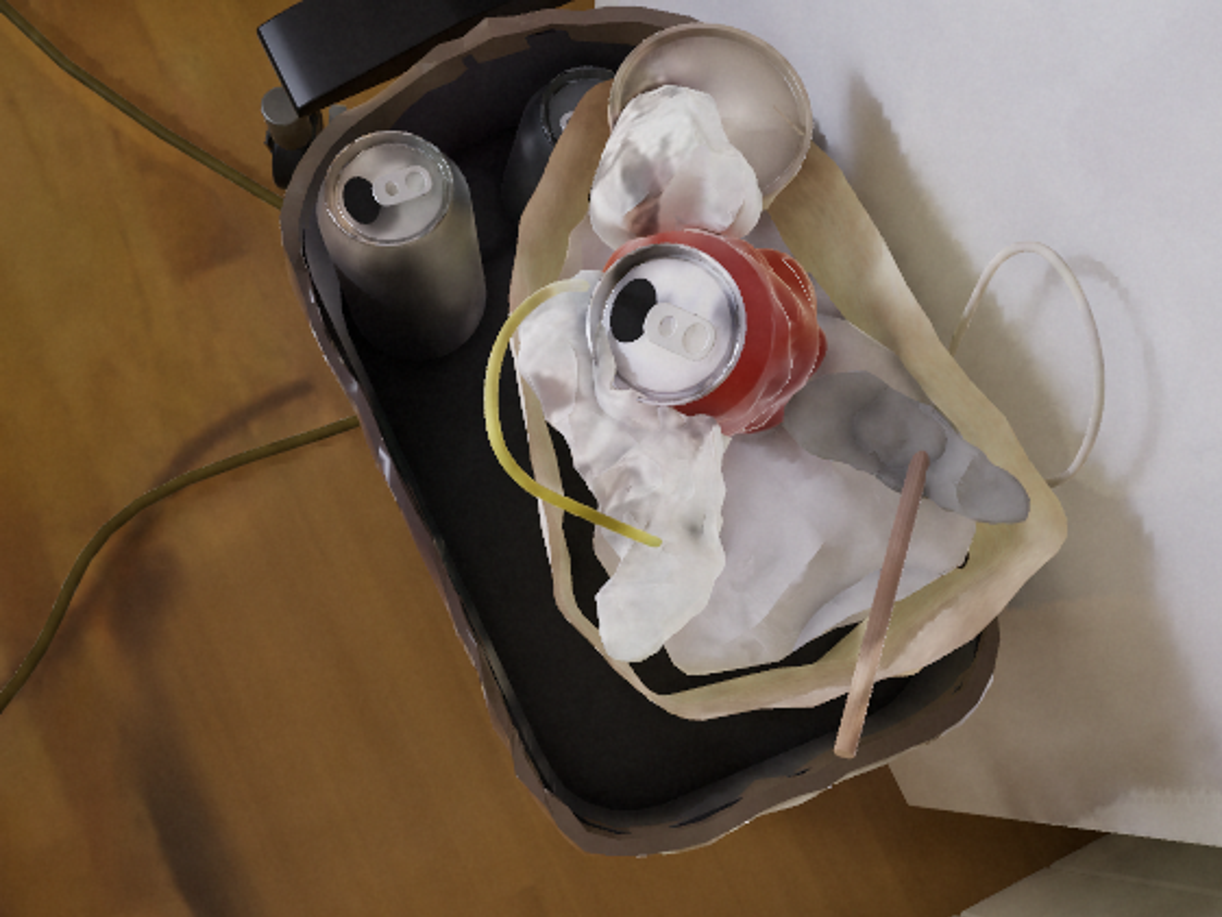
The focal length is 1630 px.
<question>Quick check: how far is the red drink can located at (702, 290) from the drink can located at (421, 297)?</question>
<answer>Straight line: 21.5 centimetres.</answer>
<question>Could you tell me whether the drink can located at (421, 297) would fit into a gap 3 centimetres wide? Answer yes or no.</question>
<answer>No</answer>
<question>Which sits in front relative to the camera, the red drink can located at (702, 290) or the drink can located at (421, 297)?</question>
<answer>The nearer one is the red drink can.</answer>
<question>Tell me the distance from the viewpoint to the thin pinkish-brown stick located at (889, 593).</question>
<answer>55.0 centimetres or so.</answer>
